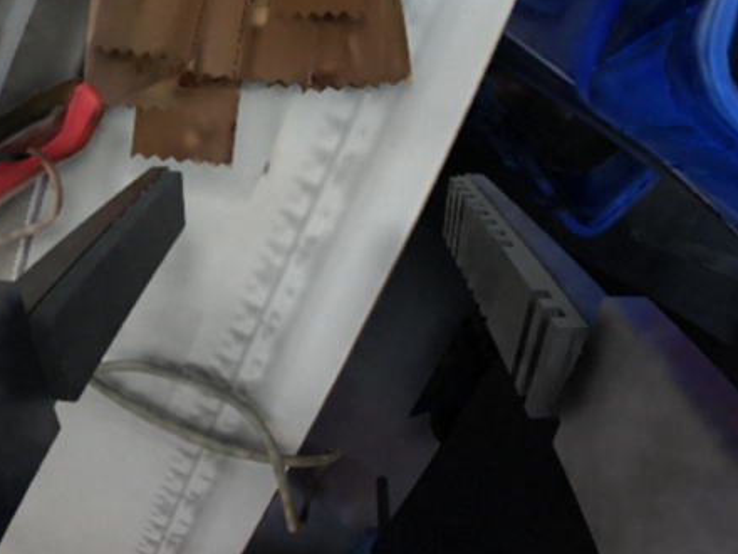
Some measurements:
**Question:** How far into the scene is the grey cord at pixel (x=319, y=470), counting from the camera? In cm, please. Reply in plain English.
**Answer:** 20.0cm, roughly.

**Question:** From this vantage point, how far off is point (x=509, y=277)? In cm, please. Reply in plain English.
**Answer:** Somewhere near 6.5cm.

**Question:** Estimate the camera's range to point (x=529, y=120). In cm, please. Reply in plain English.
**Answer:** Around 59.4cm.

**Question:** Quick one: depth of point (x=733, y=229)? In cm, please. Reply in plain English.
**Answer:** Looks like 42.6cm.

